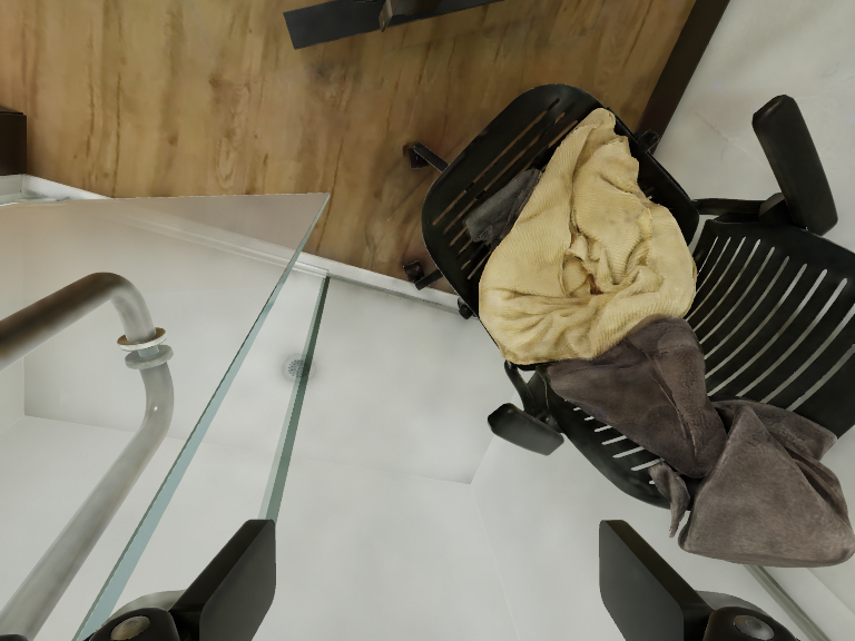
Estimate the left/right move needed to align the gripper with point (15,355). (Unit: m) Should be 0.190 m to the left.
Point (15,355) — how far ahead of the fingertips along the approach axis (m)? About 0.065 m along the axis.
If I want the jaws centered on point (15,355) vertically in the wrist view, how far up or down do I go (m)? I'd say 0.047 m up.
